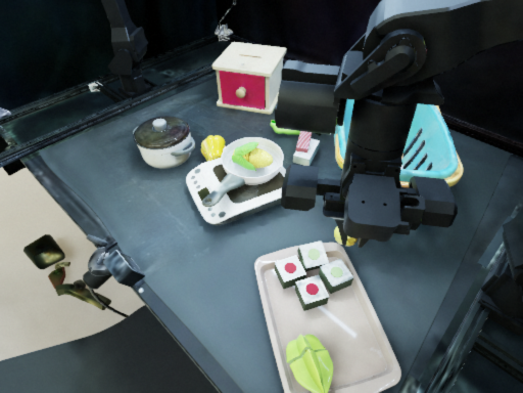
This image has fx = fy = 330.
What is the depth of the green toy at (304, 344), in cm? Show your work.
True span ≈ 4.4 cm
Opposite edges: (286, 352), (318, 339)
Apparent span = √((318 − 286)² + (352 − 339)²) = 35 px
Distance from the camera = focal length × true span / apparent span = 330 × 4.4 / 35 = 41.5 cm
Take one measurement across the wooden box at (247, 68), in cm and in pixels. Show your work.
True span ≈ 17.8 cm
Opposite edges: (241, 109), (251, 44)
Apparent span = √((251 − 241)² + (109 − 44)²) = 66 px
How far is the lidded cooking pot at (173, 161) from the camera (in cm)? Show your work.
True span ≈ 11.0 cm
Opposite edges: (143, 158), (194, 147)
Apparent span = √((194 − 143)² + (158 − 147)²) = 52 px
Distance from the camera = focal length × true span / apparent span = 330 × 11.0 / 52 = 69.8 cm
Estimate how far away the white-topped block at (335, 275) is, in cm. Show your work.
True span ≈ 4.1 cm
Opposite edges: (329, 263), (342, 288)
Apparent span = √((342 − 329)² + (288 − 263)²) = 28 px
Distance from the camera = focal length × true span / apparent span = 330 × 4.1 / 28 = 48.3 cm
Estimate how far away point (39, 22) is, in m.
0.80
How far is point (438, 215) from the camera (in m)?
0.35
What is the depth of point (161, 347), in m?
0.66
